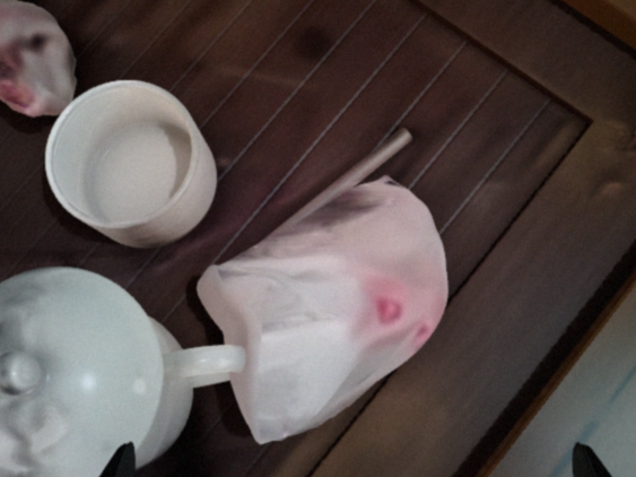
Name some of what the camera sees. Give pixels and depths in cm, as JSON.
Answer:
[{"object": "white tea cup", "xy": [95, 165], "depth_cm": 47.1}, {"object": "white pink plastic bag", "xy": [347, 335], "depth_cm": 35.9}]

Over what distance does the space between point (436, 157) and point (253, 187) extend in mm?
101

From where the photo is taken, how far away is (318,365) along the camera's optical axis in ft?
1.18

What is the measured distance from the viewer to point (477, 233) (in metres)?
0.45

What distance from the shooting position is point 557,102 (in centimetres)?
46.2

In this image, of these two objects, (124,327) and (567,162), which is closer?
(124,327)

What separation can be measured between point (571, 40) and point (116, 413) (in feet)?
1.00

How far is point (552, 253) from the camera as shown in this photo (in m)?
0.44

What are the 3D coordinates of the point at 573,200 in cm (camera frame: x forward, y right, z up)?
(44.2, 13.3, 2.0)

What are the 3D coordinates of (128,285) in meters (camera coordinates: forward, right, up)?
(0.462, -0.102, -0.025)

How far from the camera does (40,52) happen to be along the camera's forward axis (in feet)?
1.54

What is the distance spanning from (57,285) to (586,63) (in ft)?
0.97

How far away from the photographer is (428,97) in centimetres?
47.0

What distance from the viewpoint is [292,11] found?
0.49 m

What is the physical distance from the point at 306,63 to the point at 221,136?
63mm

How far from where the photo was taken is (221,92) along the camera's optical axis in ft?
1.58

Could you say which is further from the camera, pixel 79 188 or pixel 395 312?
pixel 79 188

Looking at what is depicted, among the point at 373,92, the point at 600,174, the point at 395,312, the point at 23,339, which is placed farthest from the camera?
the point at 373,92
